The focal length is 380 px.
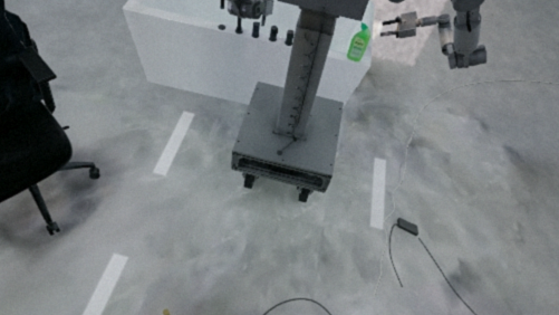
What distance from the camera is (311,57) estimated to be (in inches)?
62.97

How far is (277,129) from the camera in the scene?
2.002 m

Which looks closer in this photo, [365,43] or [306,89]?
[306,89]

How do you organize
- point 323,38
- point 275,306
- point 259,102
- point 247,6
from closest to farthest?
point 323,38, point 247,6, point 275,306, point 259,102

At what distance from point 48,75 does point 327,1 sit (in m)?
1.203

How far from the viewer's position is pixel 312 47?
1.560 meters

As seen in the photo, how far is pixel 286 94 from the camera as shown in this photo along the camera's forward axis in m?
1.792

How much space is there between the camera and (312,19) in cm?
147.2

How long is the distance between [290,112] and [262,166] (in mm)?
363

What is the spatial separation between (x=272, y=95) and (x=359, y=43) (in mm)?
563

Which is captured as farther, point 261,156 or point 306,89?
point 261,156

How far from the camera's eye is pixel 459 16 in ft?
4.733

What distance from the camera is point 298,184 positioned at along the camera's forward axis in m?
2.025

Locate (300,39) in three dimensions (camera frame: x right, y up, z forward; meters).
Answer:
(0.085, 0.474, 1.543)

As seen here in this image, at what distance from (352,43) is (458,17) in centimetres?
76.0

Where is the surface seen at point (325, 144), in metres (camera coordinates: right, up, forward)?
(0.239, 0.067, 2.005)

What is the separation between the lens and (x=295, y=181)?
79.04 inches
